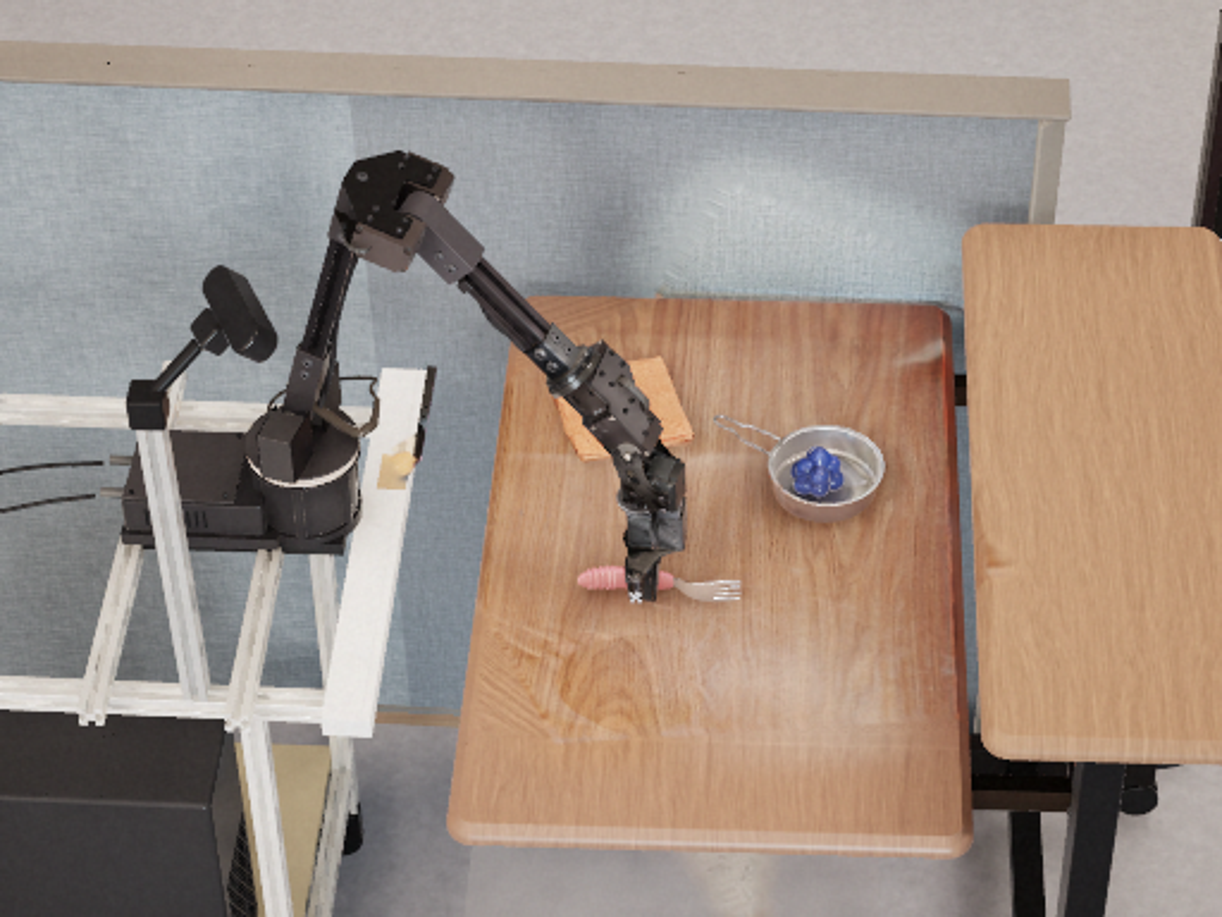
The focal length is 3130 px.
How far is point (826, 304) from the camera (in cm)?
288.0
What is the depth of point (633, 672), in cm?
255.6
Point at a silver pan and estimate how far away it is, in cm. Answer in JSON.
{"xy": [848, 450], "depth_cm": 272.6}
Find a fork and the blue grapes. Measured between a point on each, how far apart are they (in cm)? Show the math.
Fork: at (712, 593), depth ≈ 260.2 cm
Blue grapes: at (822, 471), depth ≈ 267.8 cm
Gap in the image plane ≈ 14.0 cm
Depth gap = 267.8 − 260.2 = 7.6 cm
Straight-line distance = √(gap in the image plane² + depth gap²) = √(14.0² + 7.6²) = 15.9 cm
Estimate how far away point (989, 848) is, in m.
3.218
